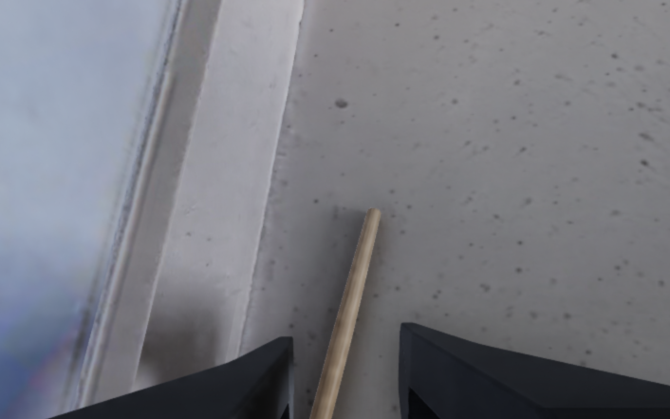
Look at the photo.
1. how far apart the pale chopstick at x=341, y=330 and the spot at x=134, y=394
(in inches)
3 inches
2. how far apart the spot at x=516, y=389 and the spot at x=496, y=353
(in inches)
1 inch
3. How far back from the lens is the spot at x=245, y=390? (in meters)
0.08 meters
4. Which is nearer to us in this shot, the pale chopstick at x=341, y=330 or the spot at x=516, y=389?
the spot at x=516, y=389
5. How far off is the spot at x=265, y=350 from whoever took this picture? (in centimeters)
11 centimeters
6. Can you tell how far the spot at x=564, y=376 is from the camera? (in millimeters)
69 millimeters
